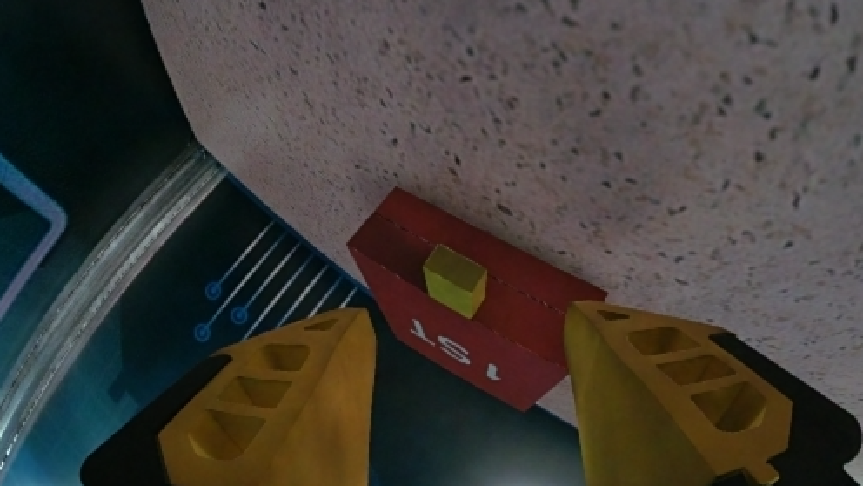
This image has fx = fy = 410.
(1) Should the end effector go left or right so it's aligned with the red case near <420, 290>?
A: left B: right
Solution: A
(2) Determine which is closer to the fingertips between the spot at <561, 126> and the spot at <270, 216>.
A: the spot at <270, 216> B: the spot at <561, 126>
Solution: B
(3) How far forward along the gripper's axis does the red case near <420, 290> sit relative to the gripper's fingertips?
A: 1.2 in B: 0.7 in
Solution: A
